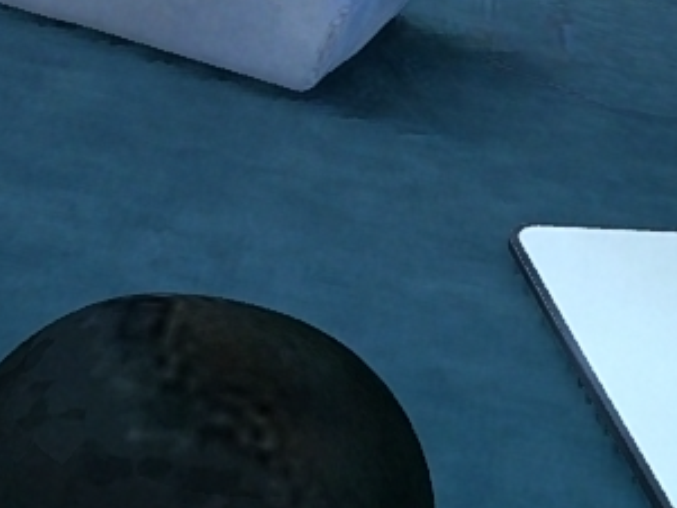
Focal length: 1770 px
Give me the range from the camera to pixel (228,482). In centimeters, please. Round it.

28

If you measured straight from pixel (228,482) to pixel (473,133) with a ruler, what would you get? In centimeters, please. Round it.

44

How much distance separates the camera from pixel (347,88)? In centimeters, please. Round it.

73

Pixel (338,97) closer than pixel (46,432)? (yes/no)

no

